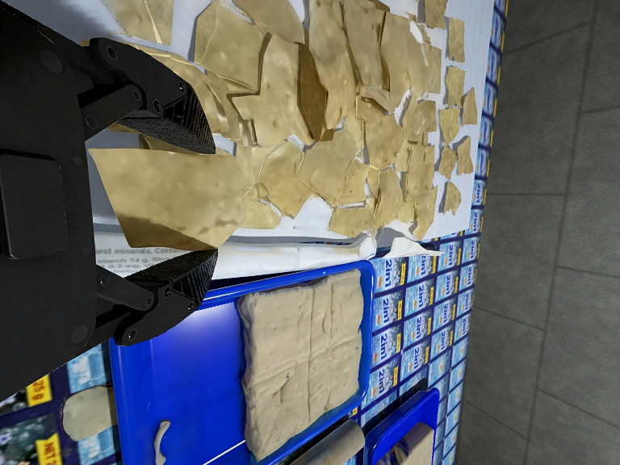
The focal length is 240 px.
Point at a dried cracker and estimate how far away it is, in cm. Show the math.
Location: (170, 188)
Endpoints: (163, 246), (168, 150)
Apparent size = √((168 - 163)² + (246 - 150)²) = 96 px
Real size ≈ 6.6 cm
Distance from the camera = focal length × real size / apparent size = 240 × 6.6 / 96 = 16.5 cm
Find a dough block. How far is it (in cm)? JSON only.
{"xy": [300, 382], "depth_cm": 33.7}
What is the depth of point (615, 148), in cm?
71.4
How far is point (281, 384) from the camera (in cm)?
31.9
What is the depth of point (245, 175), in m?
0.268
